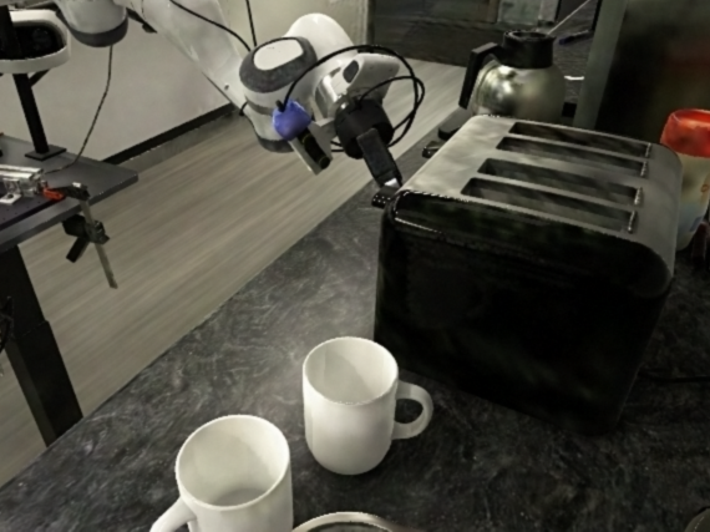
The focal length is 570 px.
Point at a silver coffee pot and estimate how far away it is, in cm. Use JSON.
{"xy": [526, 79], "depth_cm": 100.2}
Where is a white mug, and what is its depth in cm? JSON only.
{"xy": [349, 418], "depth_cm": 43.6}
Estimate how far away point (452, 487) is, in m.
0.473
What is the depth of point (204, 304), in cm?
208.9
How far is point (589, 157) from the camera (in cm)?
58.3
